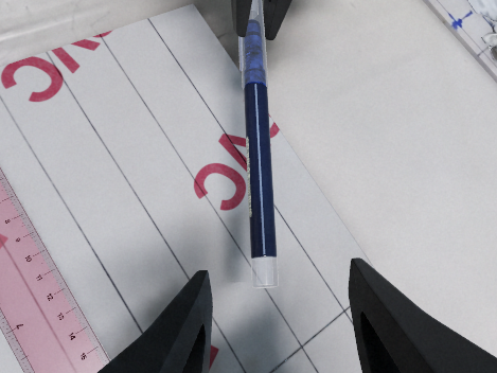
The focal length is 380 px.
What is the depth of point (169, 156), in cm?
20.8
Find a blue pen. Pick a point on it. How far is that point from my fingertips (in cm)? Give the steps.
Where the fingertips would meet: at (279, 281), depth ≈ 11.4 cm
Blue pen: at (261, 258), depth ≈ 13.7 cm
Ahead = object depth - fingertip depth = 13.7 - 11.4 = 2.3 cm
Right of the fingertips ≈ -0.6 cm
Down from the fingertips ≈ -0.2 cm
Total distance = sqrt(ahead^2 + right^2 + down^2) = sqrt(2.3^2 + (-0.6)^2 + (-0.2)^2) = 2.4 cm
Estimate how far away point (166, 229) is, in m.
0.196
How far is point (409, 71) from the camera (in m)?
0.285
